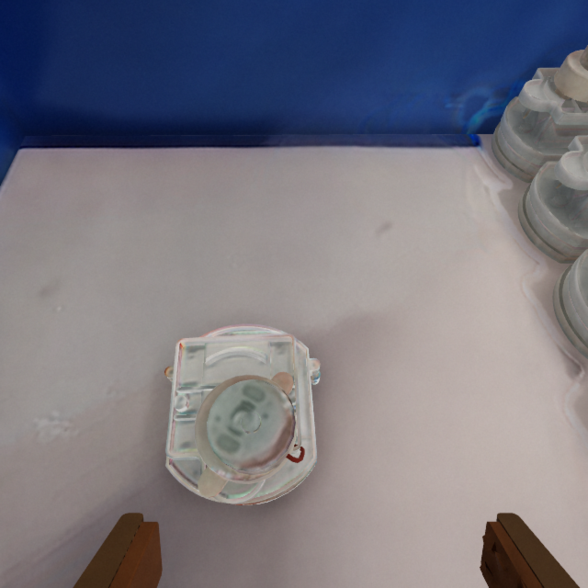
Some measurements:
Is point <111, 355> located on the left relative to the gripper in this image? Yep.
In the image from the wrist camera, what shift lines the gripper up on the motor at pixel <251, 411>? 1.7 cm to the left and 1.0 cm up.
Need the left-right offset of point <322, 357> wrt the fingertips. 1.0 cm to the right.
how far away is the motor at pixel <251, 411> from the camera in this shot 11.0 cm.
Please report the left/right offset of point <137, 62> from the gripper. 10.2 cm to the left.
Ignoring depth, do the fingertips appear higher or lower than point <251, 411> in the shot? Lower.
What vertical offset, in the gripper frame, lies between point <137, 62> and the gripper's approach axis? 15.5 cm up.
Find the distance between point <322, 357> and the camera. 19.8 cm.
